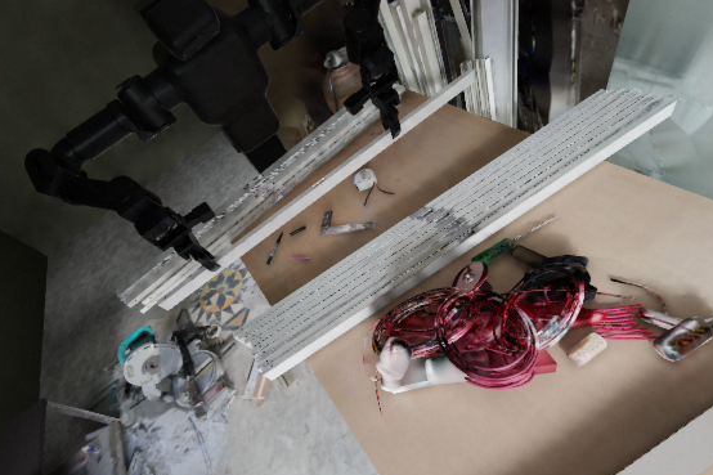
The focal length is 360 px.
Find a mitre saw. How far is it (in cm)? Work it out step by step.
Position in the image: (192, 363)
Endpoints: (170, 402), (183, 336)
Apparent span = √((183 - 170)² + (402 - 336)²) = 67 px
Real span ≈ 43.5 cm
Distance = focal length × real span / apparent span = 360 × 43.5 / 67 = 233.7 cm
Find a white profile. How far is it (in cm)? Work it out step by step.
Position in the image: (384, 139)
Endpoints: (161, 306), (474, 72)
Apparent span = √((474 - 161)² + (306 - 72)²) = 391 px
Real span ≈ 129.8 cm
Distance = focal length × real span / apparent span = 360 × 129.8 / 391 = 119.5 cm
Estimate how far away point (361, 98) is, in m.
1.030
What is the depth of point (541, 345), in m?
0.725
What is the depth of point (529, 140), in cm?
104.3
